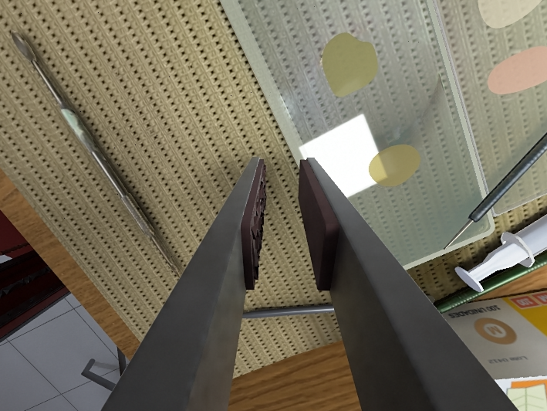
Find the distance between the spot at pixel <198, 86> and the camera. 122 mm.
how much deeper in the frame is the spot at pixel <54, 344> than the spot at pixel <79, 33> 1009 mm.
What is the depth value of the spot at pixel <158, 164>? 134 mm.
How much farther from the camera is the spot at pixel <54, 348> than the spot at pixel <184, 255>? 981 mm.
What is the true 3D distance from the spot at pixel <184, 255> to the spot at pixel <158, 164>? 63 mm.
How far is the spot at pixel <48, 7> located from the spot at pixel <198, 86>? 87 mm.
Tell me the distance from the camera to the spot at pixel <48, 7>. 113 mm.
